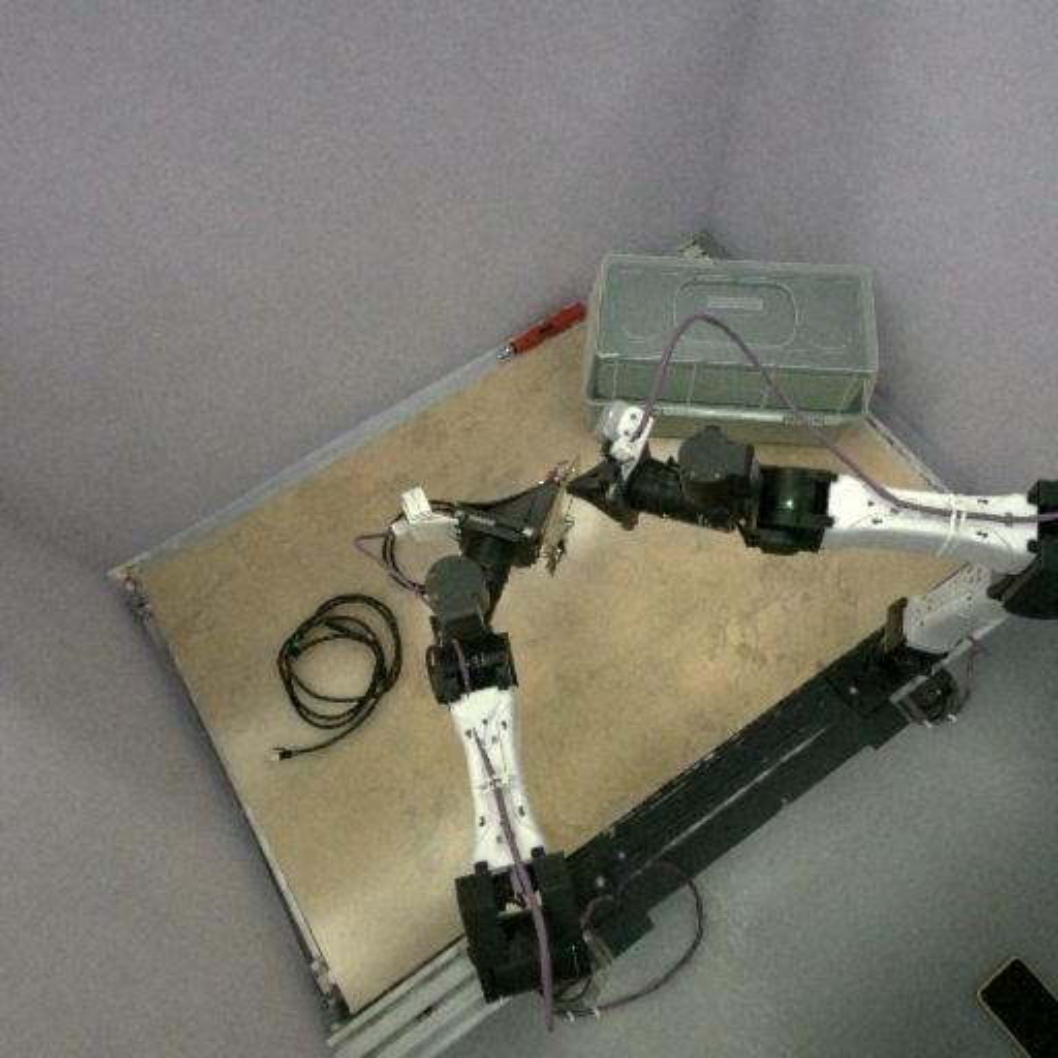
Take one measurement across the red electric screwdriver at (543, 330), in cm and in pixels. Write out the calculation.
Real span ≈ 17.9 cm
Endpoints: (498, 358), (584, 306)
Apparent span = sqrt((584 - 498)^2 + (358 - 306)^2) = 100 px
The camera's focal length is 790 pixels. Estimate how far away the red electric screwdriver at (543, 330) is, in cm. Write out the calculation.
Depth = focal length * real span / apparent span = 790 * 17.9 / 100 = 141.4 cm
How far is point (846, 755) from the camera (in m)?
1.080
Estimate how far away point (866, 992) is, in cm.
97.2
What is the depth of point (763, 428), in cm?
122.9
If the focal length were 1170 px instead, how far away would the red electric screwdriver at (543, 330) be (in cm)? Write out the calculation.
Depth = focal length * real span / apparent span = 1170 * 17.9 / 100 = 209.4 cm
